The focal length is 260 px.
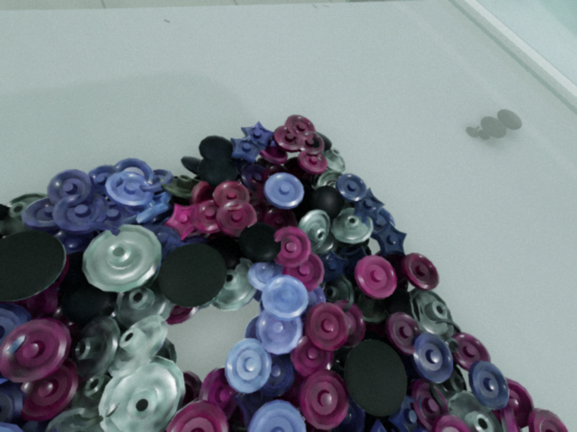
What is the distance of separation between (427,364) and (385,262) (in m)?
0.031

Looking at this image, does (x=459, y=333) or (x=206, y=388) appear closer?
(x=206, y=388)

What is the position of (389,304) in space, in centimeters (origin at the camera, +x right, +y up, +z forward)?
(3.2, -2.8, 8.4)

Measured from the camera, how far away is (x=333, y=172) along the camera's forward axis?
0.101 meters

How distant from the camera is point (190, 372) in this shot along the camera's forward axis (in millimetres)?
74

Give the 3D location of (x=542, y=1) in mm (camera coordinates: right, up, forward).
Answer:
(304, 257, 312)

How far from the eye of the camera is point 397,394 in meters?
0.064

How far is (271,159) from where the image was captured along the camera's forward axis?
0.095 meters

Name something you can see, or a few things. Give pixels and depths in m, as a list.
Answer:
- small blue button (496, 391): 0.075 m
- pale green round disc (113, 270): 0.068 m

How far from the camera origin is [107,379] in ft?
0.200

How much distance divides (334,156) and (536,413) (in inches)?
3.80

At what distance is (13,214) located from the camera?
7.0 centimetres

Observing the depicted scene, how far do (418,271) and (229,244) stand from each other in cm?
6.3

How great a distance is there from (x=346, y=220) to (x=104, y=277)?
0.074 metres

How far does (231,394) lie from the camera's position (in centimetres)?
6.8

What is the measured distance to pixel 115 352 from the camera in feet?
0.204
